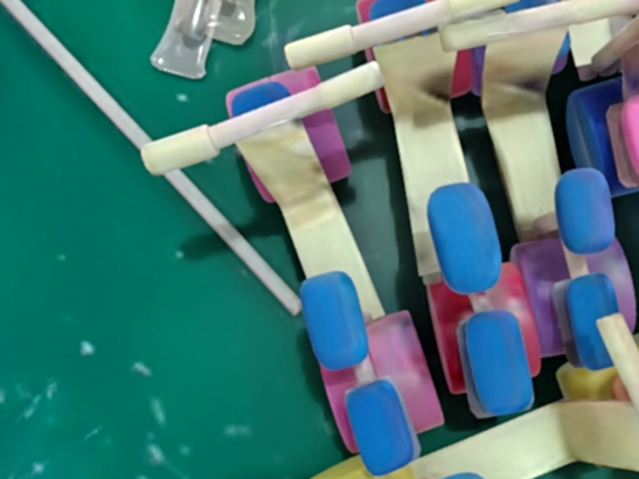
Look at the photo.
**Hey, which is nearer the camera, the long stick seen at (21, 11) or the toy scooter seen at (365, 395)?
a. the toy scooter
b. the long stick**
a

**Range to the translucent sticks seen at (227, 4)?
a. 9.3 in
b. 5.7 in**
a

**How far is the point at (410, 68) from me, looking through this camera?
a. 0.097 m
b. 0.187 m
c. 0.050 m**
b

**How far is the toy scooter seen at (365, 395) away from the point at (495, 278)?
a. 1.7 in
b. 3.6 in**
a

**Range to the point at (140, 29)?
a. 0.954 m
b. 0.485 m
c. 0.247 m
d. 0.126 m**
c

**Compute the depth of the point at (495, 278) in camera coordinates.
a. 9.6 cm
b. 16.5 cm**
b

